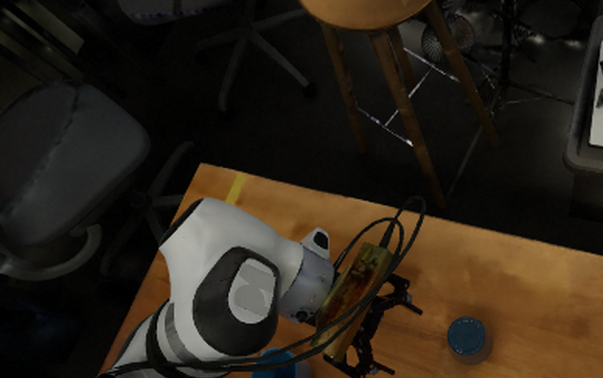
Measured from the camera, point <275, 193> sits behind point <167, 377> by 50 centimeters.
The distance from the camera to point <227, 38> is 216 centimeters.
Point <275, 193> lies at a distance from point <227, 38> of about 139 centimeters.
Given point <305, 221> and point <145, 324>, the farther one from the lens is point <305, 221>.
